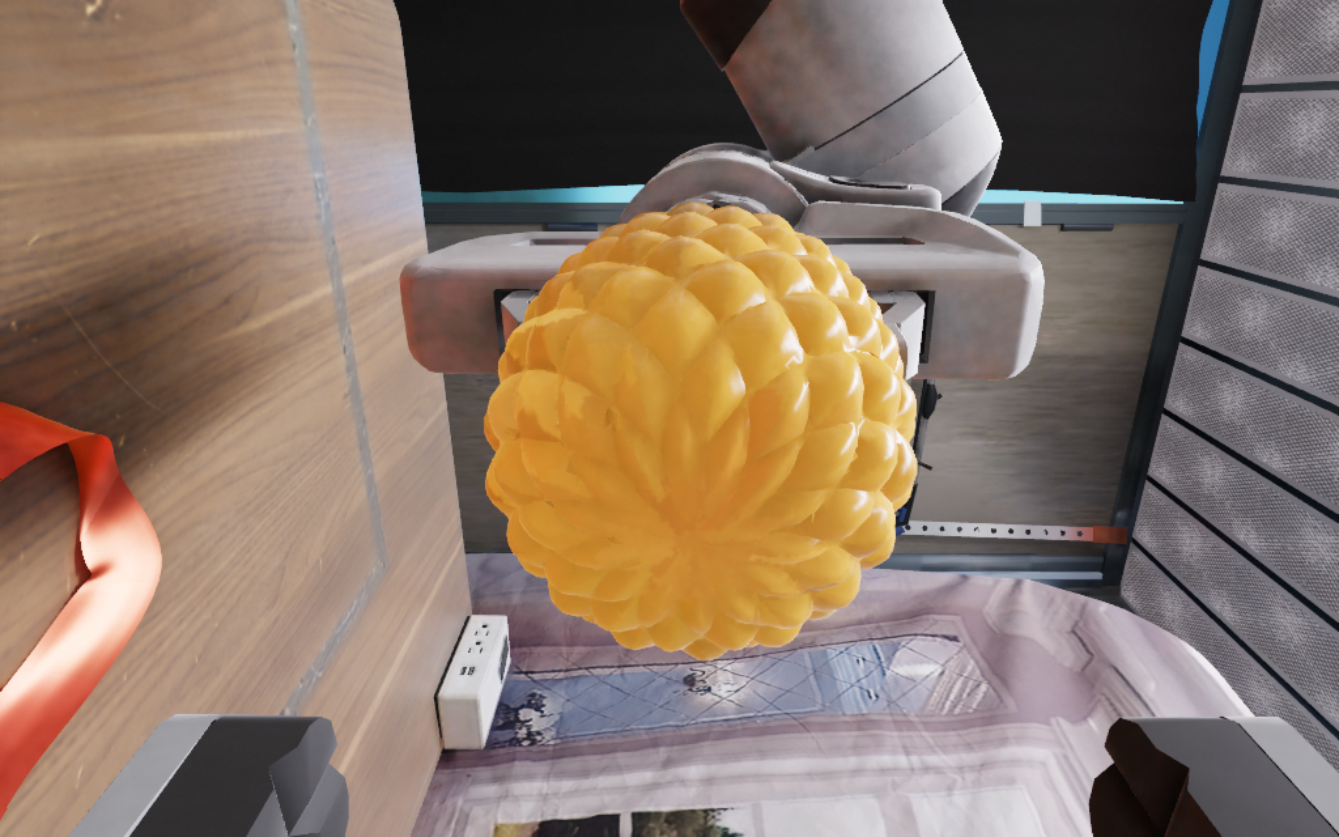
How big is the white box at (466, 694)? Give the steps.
Actual size ≈ 15.4 cm
Edges: (450, 749), (492, 614)
Size in the image = √((492 - 450)² + (749 - 614)²) = 141 px
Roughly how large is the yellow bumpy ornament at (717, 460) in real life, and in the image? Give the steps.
Actual size ≈ 8.4 cm
Edges: (573, 255), (828, 617)
Size in the image = √((828 - 573)² + (617 - 255)²) = 443 px
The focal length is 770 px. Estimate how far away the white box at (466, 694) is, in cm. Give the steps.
Distance from the camera = focal length × actual size / size in the image = 770 × 15.4 / 141 = 84.1 cm
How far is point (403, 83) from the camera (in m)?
0.716
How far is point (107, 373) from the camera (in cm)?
34.7
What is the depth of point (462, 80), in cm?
176.8
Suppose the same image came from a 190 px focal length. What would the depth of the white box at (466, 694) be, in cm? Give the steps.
Distance from the camera = focal length × actual size / size in the image = 190 × 15.4 / 141 = 20.8 cm
